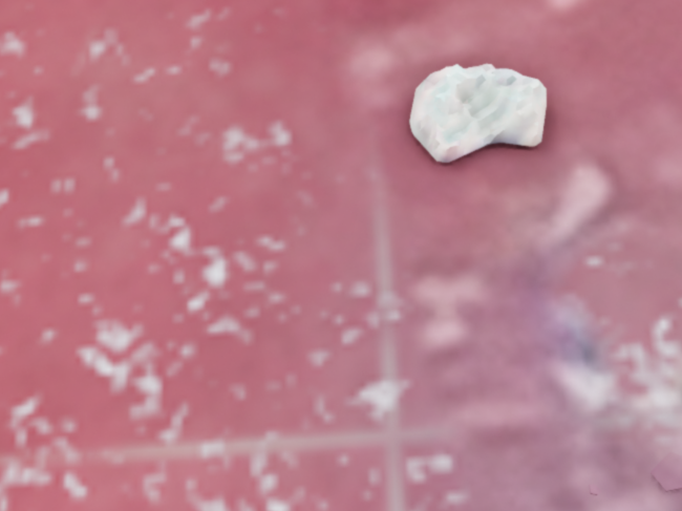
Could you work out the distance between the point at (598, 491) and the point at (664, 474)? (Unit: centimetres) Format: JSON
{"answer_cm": 2.7}
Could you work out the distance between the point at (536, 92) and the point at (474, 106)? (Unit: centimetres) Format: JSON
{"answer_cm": 2.8}
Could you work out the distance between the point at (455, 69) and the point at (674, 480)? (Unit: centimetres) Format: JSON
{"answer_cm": 19.4}
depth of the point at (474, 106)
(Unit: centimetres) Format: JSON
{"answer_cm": 55.9}
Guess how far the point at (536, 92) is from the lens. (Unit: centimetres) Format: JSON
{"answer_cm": 55.0}
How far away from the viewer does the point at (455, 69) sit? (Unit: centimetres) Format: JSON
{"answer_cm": 55.3}
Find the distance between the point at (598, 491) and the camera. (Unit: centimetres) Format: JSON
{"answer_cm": 50.3}
